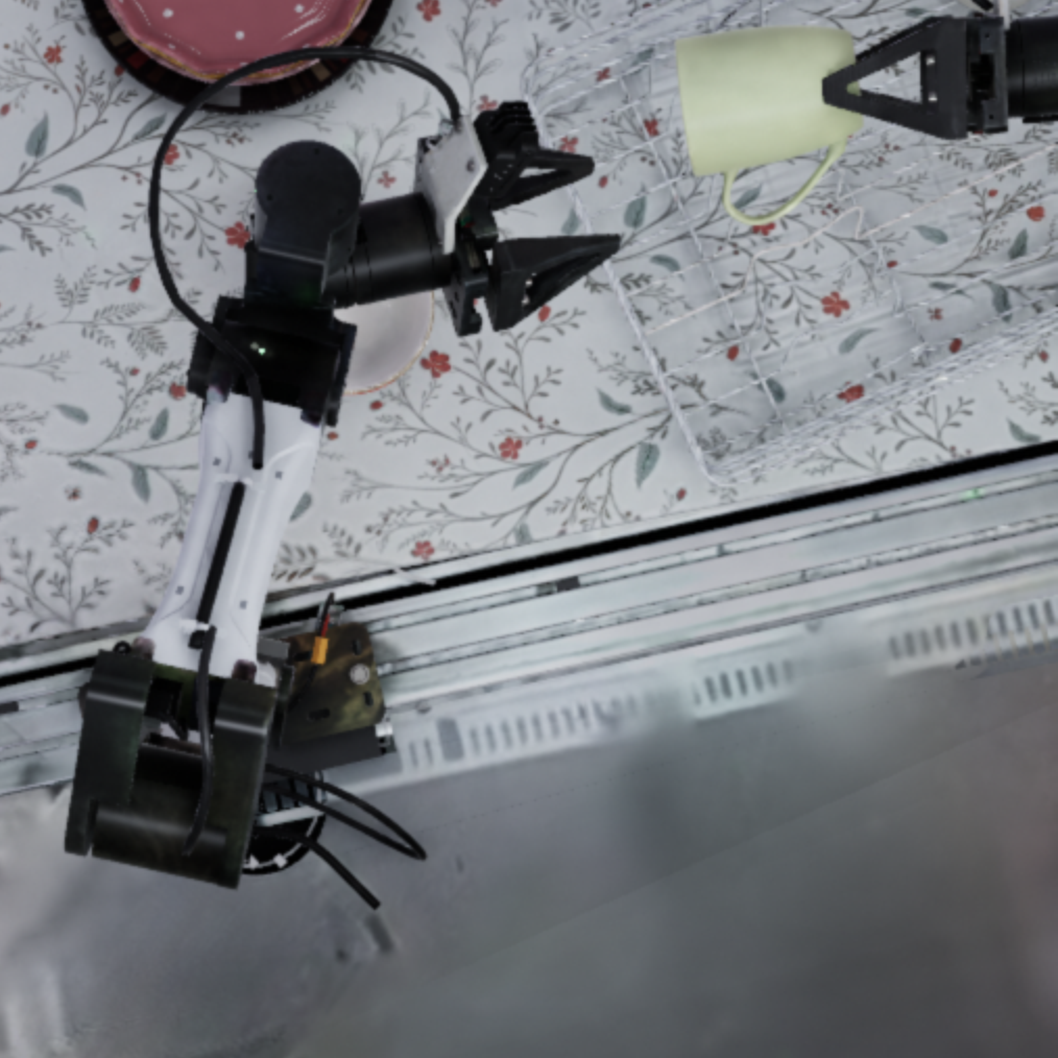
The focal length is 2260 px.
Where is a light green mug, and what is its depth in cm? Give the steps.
Pixel: (758, 82)
Opposite edges: (761, 27), (784, 214)
Apparent size = √((784 − 761)² + (214 − 27)²) = 188 px
Physical size ≈ 11.4 cm
Distance from the camera = focal length × physical size ÷ apparent size = 2260 × 11.4 ÷ 188 = 137.0 cm
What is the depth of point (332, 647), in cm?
153.0
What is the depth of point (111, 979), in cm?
153.4
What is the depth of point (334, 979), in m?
1.534
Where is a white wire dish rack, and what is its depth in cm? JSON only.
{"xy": [635, 328], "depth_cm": 144.8}
